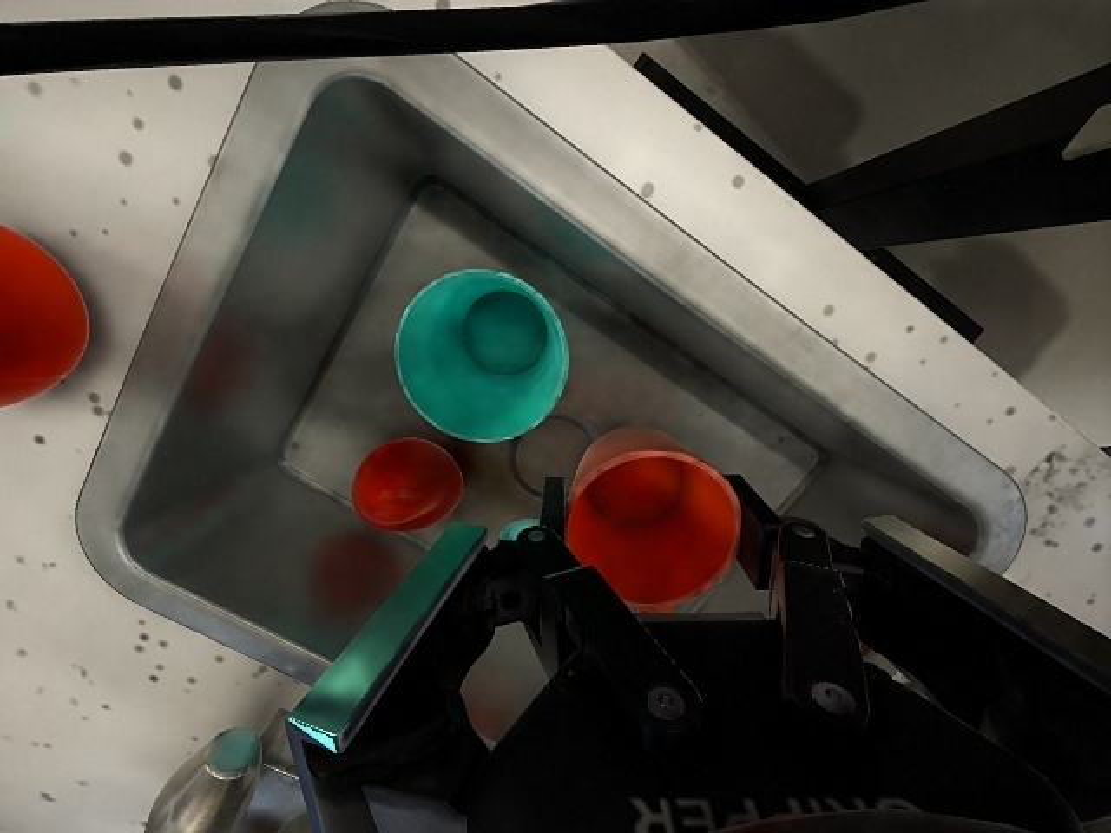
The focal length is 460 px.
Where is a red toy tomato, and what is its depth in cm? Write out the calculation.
Location: (394, 488)
Opposite edges: (352, 485), (463, 485)
Apparent size = 463 - 352 = 111 px
Physical size ≈ 4.3 cm
Depth = focal length · physical size / apparent size = 460 · 4.3 / 111 = 17.8 cm
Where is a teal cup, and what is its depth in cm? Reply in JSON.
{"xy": [497, 372], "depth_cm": 19.3}
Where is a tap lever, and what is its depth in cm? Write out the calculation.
Location: (217, 804)
Opposite edges: (177, 768), (246, 809)
Apparent size = √((246 - 177)² + (809 - 768)²) = 80 px
Physical size ≈ 2.0 cm
Depth = focal length · physical size / apparent size = 460 · 2.0 / 80 = 11.5 cm
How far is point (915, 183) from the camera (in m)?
0.37
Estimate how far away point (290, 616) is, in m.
0.16
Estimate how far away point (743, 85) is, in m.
0.59
